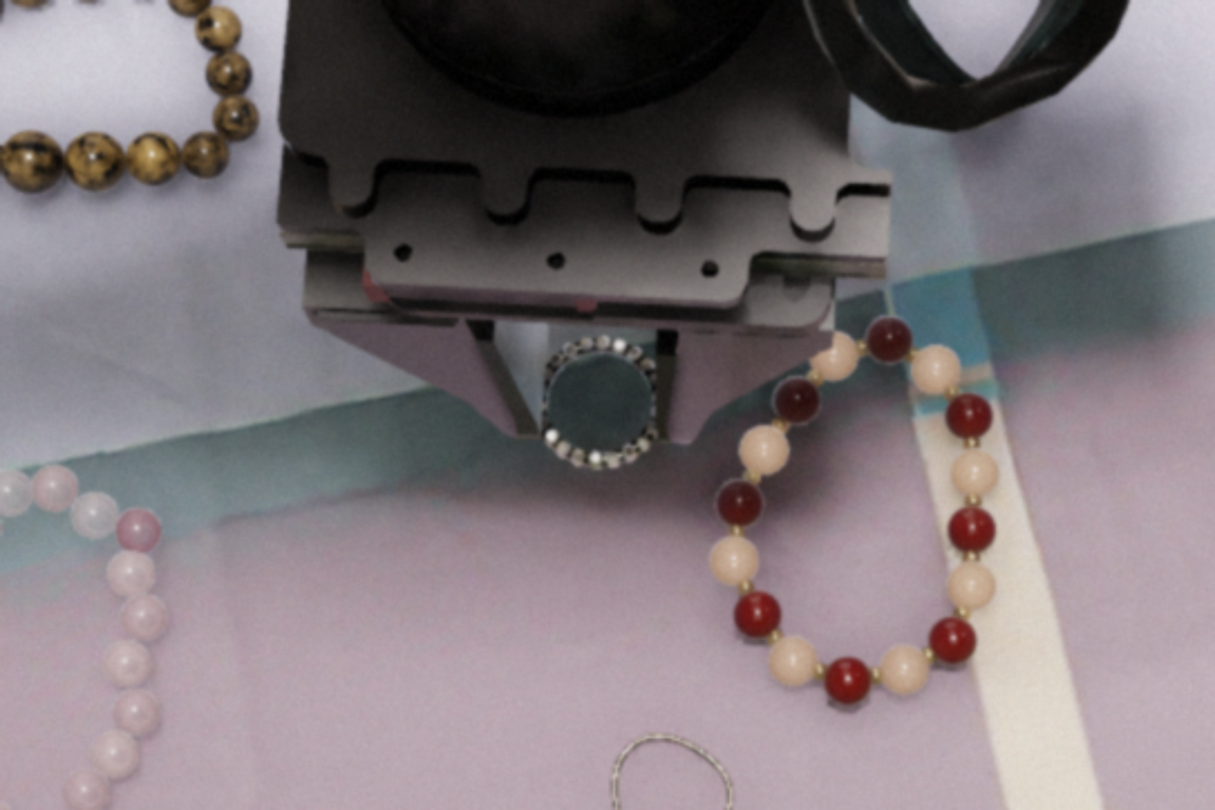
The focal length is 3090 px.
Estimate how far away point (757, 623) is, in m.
0.510
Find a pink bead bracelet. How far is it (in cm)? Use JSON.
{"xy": [97, 506], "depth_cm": 51.5}
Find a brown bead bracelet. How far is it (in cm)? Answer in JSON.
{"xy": [151, 155], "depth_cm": 52.4}
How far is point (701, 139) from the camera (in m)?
0.399
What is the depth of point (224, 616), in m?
0.519
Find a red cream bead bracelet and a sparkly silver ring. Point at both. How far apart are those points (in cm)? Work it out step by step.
Red cream bead bracelet: at (978, 591), depth ~ 51.0 cm
Sparkly silver ring: at (629, 354), depth ~ 49.5 cm
Difference in the image plane ~ 6.9 cm
Depth difference = 51.0 - 49.5 = 1.5 cm
Total distance = sqrt(difference in the image plane**2 + depth difference**2) = sqrt(6.9**2 + 1.5**2) = 7.1 cm
